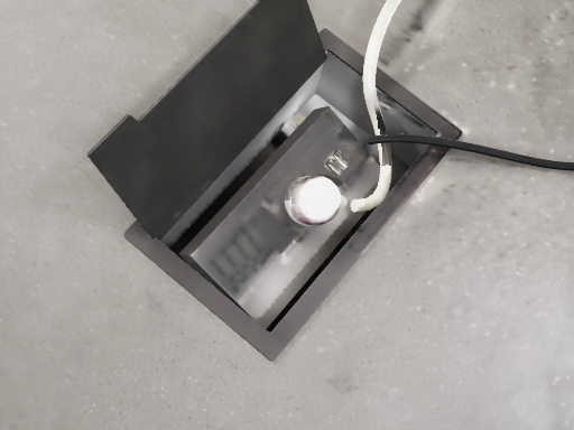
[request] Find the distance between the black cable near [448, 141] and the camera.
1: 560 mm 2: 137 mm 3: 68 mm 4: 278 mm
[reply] 1
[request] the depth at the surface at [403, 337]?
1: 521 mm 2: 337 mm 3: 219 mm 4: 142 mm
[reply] 1
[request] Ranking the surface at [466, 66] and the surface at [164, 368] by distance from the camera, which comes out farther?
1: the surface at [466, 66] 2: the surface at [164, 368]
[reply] 1
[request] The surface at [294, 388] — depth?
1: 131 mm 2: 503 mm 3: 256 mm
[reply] 2
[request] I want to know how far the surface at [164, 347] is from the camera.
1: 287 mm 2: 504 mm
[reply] 2
